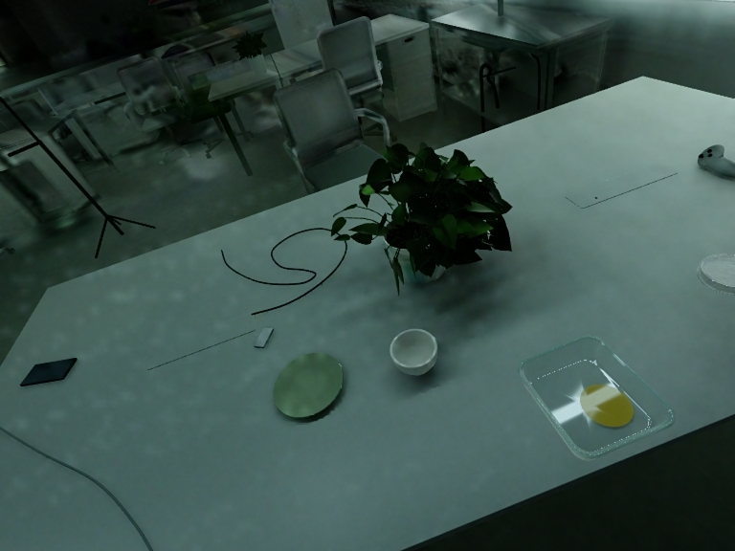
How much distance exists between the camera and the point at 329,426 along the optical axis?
29.90 inches

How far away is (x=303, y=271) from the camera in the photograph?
115.0 centimetres

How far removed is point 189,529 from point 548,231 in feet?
3.42

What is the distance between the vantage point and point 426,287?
97.8cm

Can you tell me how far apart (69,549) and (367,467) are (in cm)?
57.2

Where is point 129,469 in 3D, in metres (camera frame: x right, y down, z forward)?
(-0.496, 0.404, 0.795)

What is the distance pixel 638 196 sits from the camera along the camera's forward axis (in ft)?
3.41

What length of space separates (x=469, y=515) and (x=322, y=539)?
0.24 metres

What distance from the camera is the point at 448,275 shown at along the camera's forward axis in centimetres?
98.9

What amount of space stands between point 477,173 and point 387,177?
0.775ft

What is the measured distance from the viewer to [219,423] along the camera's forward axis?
82.5 centimetres

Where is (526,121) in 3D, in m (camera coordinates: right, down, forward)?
(0.635, -0.612, 1.519)

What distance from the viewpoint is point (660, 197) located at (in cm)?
101.6

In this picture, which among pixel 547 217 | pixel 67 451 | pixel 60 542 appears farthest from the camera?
pixel 547 217

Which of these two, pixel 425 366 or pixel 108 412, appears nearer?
pixel 425 366

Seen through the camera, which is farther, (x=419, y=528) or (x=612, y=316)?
(x=612, y=316)

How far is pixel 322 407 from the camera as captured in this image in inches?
30.56
